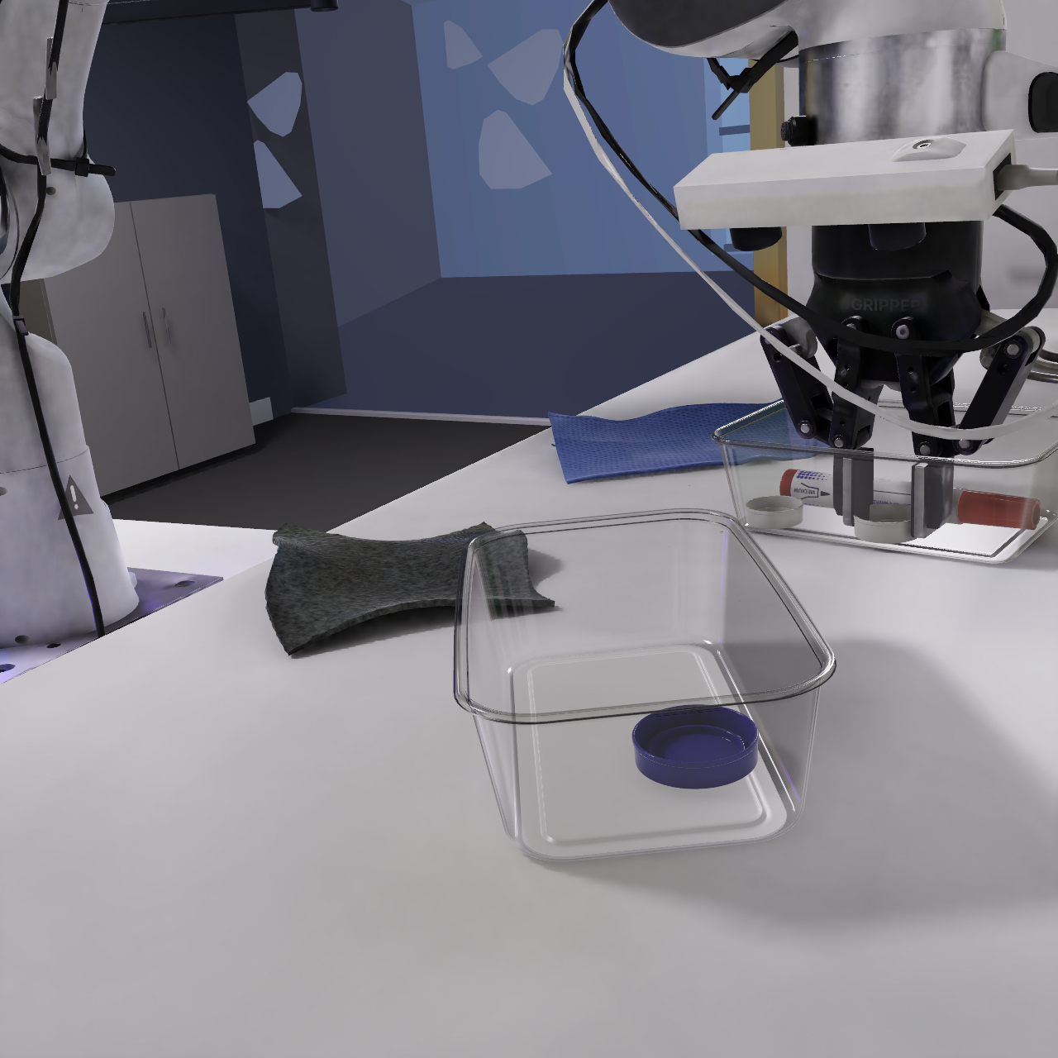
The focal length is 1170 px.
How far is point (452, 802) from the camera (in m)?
0.381
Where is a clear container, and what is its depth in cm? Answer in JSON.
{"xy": [631, 723], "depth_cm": 31.8}
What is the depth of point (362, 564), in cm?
58.9
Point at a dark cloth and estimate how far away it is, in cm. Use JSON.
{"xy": [305, 573], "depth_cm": 55.5}
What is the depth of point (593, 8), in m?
0.574
